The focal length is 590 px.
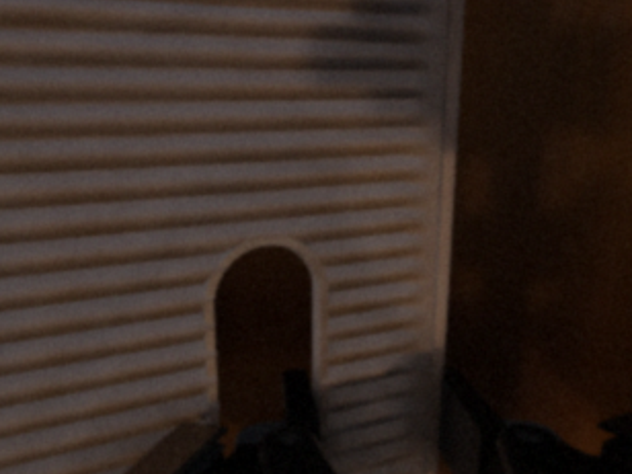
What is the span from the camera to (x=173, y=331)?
0.394ft

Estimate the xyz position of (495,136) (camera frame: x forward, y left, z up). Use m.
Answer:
(0.407, -0.118, 0.066)

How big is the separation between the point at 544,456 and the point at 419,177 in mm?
67

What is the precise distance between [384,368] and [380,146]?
55 millimetres

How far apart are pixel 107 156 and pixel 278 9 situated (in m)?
0.05

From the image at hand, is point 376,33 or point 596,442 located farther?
point 596,442

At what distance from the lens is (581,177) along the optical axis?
1.253 ft

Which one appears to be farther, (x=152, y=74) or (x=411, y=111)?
(x=411, y=111)

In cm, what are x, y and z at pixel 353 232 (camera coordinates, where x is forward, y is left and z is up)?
(13.9, -0.9, 0.1)

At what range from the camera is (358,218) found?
0.14m

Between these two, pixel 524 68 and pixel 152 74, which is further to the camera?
pixel 524 68

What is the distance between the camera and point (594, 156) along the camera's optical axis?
14.84 inches

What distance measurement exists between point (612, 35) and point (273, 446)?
1.135 feet

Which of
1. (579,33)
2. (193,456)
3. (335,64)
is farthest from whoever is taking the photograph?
(579,33)

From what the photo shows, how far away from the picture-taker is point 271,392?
485 millimetres

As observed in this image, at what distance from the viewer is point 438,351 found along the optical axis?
15.6cm

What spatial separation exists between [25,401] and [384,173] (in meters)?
0.09

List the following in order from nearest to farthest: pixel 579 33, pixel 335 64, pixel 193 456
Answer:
pixel 193 456 < pixel 335 64 < pixel 579 33

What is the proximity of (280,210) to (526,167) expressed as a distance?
1.011ft

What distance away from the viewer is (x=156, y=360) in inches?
4.70

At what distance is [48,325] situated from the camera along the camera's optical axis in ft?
0.35

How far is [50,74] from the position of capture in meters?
0.10

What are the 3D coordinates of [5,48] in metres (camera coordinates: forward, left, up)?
(0.099, 0.053, 0.032)
